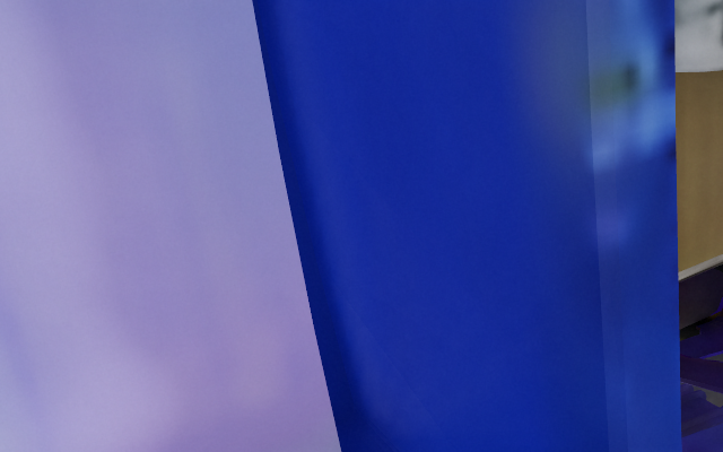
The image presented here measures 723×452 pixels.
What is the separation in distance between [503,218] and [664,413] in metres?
0.046

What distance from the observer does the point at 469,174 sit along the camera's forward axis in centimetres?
14.4

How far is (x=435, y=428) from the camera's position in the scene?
0.645 feet

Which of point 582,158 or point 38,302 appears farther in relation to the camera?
point 38,302

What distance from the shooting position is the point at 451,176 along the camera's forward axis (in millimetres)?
150

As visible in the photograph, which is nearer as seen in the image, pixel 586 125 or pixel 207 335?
pixel 586 125

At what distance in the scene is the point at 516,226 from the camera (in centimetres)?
13.6

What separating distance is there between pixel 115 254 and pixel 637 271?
0.435 feet

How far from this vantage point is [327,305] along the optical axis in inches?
9.59

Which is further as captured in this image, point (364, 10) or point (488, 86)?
point (364, 10)

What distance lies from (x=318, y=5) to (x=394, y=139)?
4.0 centimetres

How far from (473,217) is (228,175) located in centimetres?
8.0

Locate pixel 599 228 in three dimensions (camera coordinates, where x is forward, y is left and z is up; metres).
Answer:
(0.118, -0.039, 0.000)

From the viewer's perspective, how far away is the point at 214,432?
219mm

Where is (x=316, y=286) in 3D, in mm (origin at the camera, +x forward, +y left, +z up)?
(240, 15, -20)

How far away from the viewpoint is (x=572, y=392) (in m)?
0.137

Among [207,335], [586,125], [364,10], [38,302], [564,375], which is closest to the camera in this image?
[586,125]

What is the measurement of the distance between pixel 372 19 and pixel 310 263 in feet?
0.328

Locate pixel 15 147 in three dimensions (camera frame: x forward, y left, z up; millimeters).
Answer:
(176, 84, 19)

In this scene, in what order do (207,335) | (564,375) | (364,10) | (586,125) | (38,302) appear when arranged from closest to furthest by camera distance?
(586,125) → (564,375) → (364,10) → (38,302) → (207,335)

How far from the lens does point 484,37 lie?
127mm

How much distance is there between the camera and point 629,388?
0.128 meters
